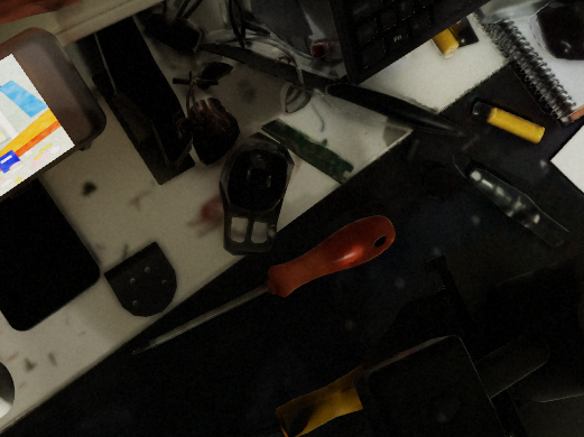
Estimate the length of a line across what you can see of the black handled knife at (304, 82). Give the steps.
Physical size ≈ 23.0 cm
Edge pixels: (197, 47), (466, 135)
Size in the image = √((466 - 197)² + (135 - 47)²) = 283 px
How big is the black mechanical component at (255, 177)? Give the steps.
Physical size ≈ 9.6 cm
Edge pixels: (237, 255), (265, 135)
Size in the image = √((265 - 237)² + (255 - 135)²) = 123 px
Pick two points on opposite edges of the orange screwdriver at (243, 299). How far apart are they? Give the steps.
Physical size ≈ 19.8 cm
Edge pixels: (135, 354), (392, 225)
Size in the image = √((392 - 135)² + (354 - 225)²) = 288 px
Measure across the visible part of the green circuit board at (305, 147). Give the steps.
Physical size ≈ 7.6 cm
Edge pixels: (267, 123), (348, 175)
Size in the image = √((348 - 267)² + (175 - 123)²) = 96 px
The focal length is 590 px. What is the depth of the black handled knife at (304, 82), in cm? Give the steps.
Depth = focal length · physical size / size in the image = 590 · 23.0 / 283 = 48.0 cm
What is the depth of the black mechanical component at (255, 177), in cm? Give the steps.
Depth = focal length · physical size / size in the image = 590 · 9.6 / 123 = 46.0 cm
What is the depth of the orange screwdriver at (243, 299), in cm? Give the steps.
Depth = focal length · physical size / size in the image = 590 · 19.8 / 288 = 40.6 cm
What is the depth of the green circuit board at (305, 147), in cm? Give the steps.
Depth = focal length · physical size / size in the image = 590 · 7.6 / 96 = 46.7 cm
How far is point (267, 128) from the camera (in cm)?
46.4
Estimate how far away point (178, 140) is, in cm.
42.7
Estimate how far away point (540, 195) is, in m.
0.488
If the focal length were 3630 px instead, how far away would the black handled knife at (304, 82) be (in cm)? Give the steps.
Depth = focal length · physical size / size in the image = 3630 · 23.0 / 283 = 295.0 cm
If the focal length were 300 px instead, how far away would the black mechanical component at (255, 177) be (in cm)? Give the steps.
Depth = focal length · physical size / size in the image = 300 · 9.6 / 123 = 23.4 cm
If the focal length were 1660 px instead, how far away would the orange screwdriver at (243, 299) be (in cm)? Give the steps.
Depth = focal length · physical size / size in the image = 1660 · 19.8 / 288 = 114.1 cm
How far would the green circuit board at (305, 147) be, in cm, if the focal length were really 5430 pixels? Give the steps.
Depth = focal length · physical size / size in the image = 5430 · 7.6 / 96 = 429.9 cm
